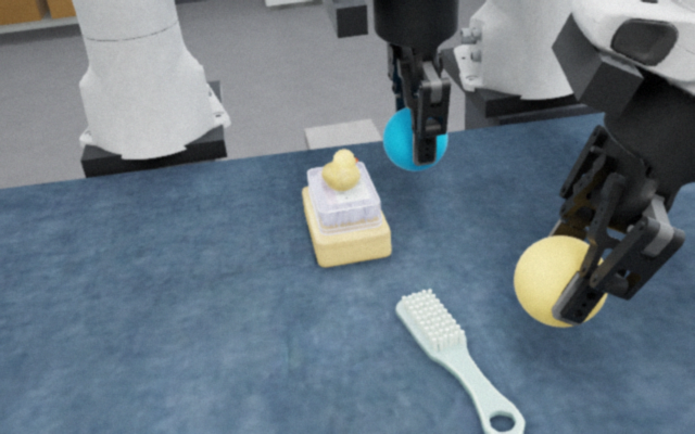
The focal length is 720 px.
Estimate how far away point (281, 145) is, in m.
2.58
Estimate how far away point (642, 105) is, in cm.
41.9
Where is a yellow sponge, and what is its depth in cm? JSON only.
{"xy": [380, 247], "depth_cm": 66.8}
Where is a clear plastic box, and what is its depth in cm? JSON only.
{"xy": [353, 216], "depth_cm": 65.9}
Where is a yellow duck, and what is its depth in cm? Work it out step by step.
Position in the image: (341, 167)
Endpoints: (328, 186), (356, 158)
Size in the image = √((356 - 328)² + (186 - 158)²) = 40 px
True size ≈ 3.7 cm
Depth = focal length × true size / size in the image = 720 × 3.7 / 40 = 66.6 cm
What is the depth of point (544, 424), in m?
0.50
